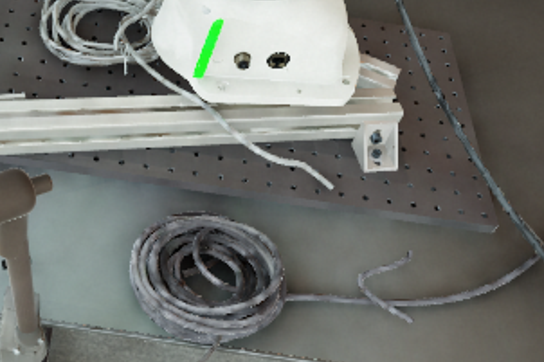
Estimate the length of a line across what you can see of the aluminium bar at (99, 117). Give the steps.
Real span ≈ 5.2 cm
Endpoints: (99, 97), (101, 149)
Span in pixels = √((101 - 99)² + (149 - 97)²) = 52 px
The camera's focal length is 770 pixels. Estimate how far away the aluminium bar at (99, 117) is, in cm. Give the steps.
Depth = focal length · real span / span in pixels = 770 · 5.2 / 52 = 77.0 cm
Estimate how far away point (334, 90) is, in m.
0.785
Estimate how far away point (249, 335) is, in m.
0.694
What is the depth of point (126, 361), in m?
1.547
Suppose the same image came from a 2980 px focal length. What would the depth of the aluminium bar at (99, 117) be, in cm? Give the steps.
Depth = focal length · real span / span in pixels = 2980 · 5.2 / 52 = 298.0 cm
